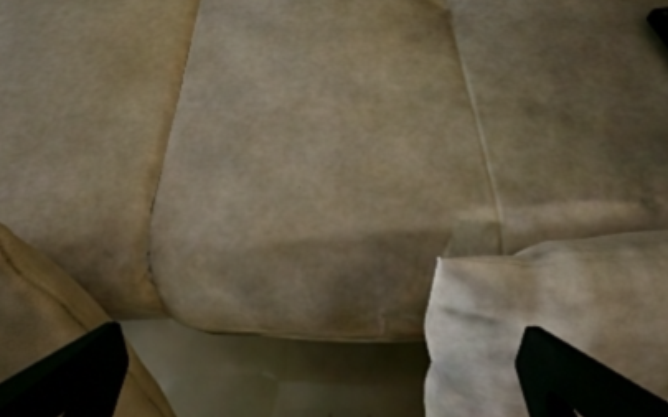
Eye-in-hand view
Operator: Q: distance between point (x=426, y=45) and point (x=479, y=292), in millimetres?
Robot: ~296 millimetres
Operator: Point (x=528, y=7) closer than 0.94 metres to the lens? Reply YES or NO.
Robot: YES.
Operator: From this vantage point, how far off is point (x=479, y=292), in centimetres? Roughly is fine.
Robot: Approximately 22 centimetres.
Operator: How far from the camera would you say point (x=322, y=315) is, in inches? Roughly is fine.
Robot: Maybe 14 inches.
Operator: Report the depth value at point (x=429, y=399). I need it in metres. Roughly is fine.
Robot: It's 0.31 metres away.
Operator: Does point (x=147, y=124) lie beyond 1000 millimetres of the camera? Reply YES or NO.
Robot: NO.
